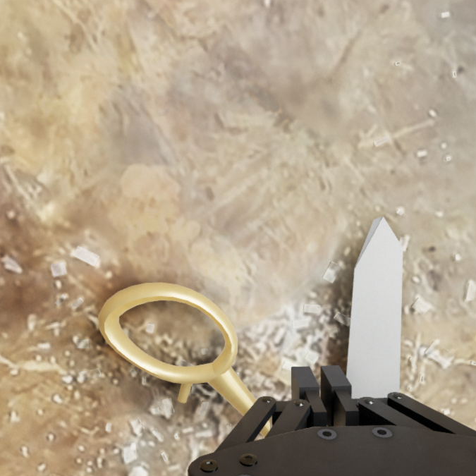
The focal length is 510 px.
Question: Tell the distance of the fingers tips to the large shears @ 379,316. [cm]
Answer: 3.7 cm

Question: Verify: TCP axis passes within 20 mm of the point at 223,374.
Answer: No

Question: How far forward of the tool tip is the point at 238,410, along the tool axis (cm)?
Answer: 0.7 cm

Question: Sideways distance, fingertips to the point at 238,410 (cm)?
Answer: Left by 2.8 cm

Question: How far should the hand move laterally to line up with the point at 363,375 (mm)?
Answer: Right by 22 mm

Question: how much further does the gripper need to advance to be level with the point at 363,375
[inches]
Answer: 0.3 in

